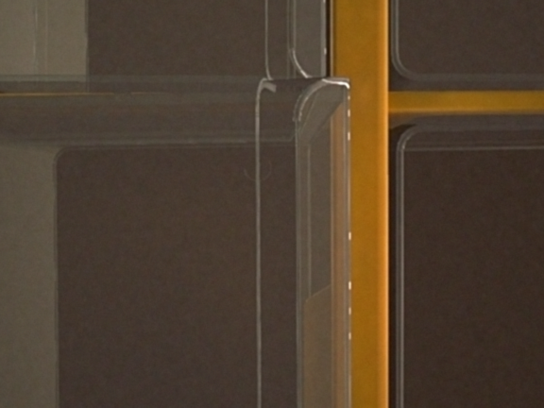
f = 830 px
(1) If you stretched a string from the surface at (426, 109) straight to the surface at (373, 374), how long would it be, in inches? A rough figure will do.
Solution: Roughly 2 inches.
(2) Depth estimate for the surface at (373, 374), please. [inches] A rough figure will do.
Solution: Roughly 7 inches.
(3) Give an estimate of the distance between the surface at (487, 93) and the surface at (378, 66). [inches] A rough figure will do.
Solution: Roughly 1 inch.
(4) Checking: how far is the surface at (378, 66) from my camera right now, in inches? A rough figure will do.
Solution: Roughly 7 inches.
(5) From the camera, how far is the surface at (487, 93), in inches? A rough figure will do.
Solution: Roughly 7 inches.
(6) what is distance of the surface at (426, 109) to the camera
[inches] A rough figure will do.
Solution: Roughly 7 inches.
(7) what is distance of the surface at (346, 30) to the camera
[inches] A rough figure will do.
Solution: Roughly 7 inches.
